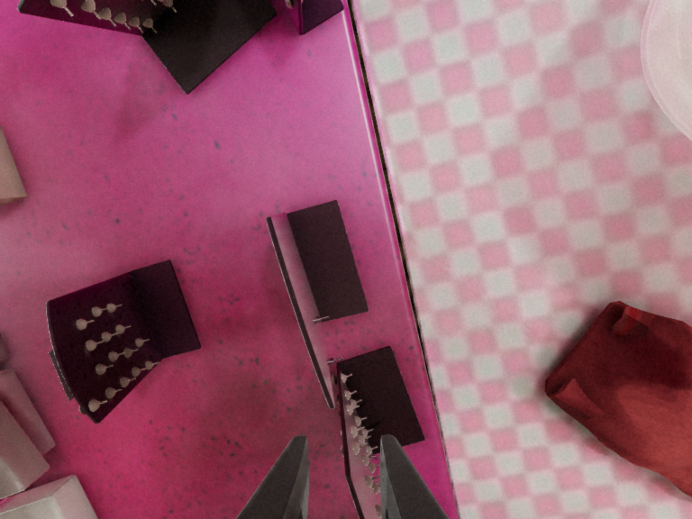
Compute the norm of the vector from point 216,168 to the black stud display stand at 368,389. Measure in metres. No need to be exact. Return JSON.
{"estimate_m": 0.14}

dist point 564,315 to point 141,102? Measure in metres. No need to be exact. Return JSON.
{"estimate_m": 0.24}

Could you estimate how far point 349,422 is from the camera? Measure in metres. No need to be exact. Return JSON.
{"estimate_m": 0.19}

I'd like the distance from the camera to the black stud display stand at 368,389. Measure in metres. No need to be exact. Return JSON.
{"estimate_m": 0.23}

